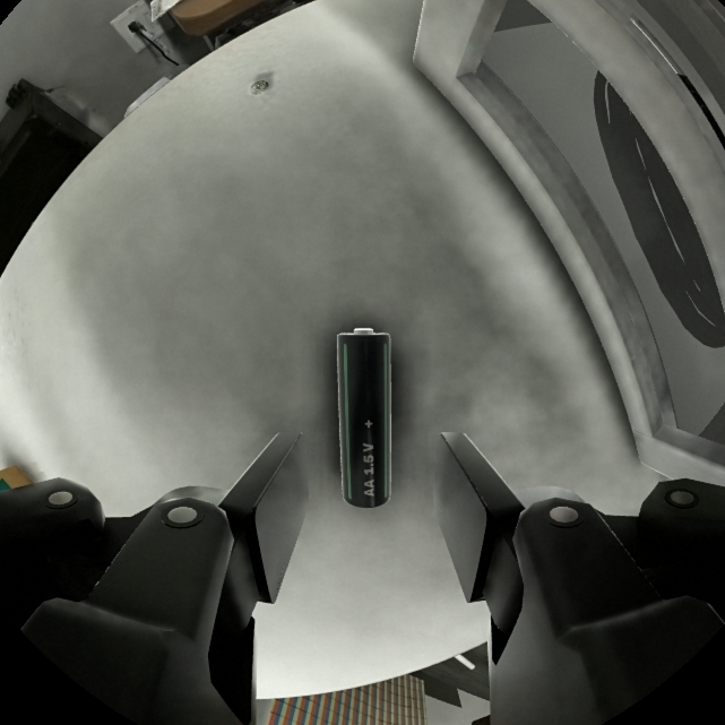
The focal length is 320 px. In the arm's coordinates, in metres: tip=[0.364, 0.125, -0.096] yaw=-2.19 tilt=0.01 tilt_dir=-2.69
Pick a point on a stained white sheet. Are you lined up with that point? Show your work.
Stained white sheet: pixel (161, 13)
Going straight down, the gripper lands at: (371, 464)
Gap right in the picture ≈ -0.203 m
Gap up in the picture ≈ 0.333 m
Picture right, in the arm's axes = (cos(yaw), sin(yaw)) = (cos(-2.19), sin(-2.19)) = (-0.580, -0.814)
Picture up, in the arm's axes = (-sin(yaw), cos(yaw)) = (0.814, -0.580)
Move = gap right × picture right + gap up × picture up = -0.203 × (-0.580, -0.814) + 0.333 × (0.814, -0.580) = (0.389, -0.028) m
Target = tip + move = (0.364, 0.125) + (0.389, -0.028) = (0.753, 0.097) m
Length of the move = √(0.389² + (-0.028)²) = 0.390 m
Lined up (within 0.02 m)? 0.390 ≥ 0.02, so no
